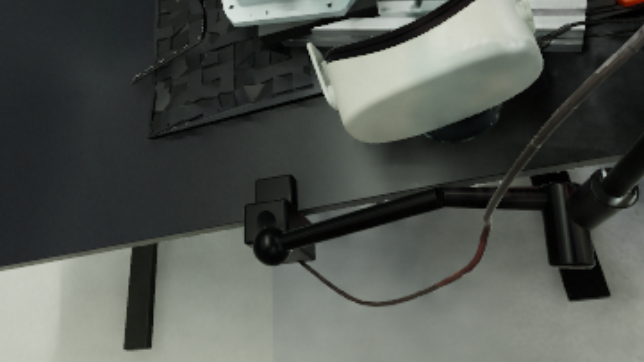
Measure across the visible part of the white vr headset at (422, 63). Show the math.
Actual size ≈ 18.0 cm
Opposite edges: (333, 107), (531, 12)
Size in the image = √((531 - 333)² + (107 - 12)²) = 220 px
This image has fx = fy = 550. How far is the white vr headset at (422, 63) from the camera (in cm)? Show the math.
Distance from the camera = focal length · actual size / size in the image = 550 · 18.0 / 220 = 45.0 cm
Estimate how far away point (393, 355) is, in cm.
114.4
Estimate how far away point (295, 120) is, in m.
0.664
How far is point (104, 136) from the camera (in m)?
0.787
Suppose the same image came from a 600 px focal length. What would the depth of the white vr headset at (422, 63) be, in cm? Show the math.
Distance from the camera = focal length · actual size / size in the image = 600 · 18.0 / 220 = 49.1 cm
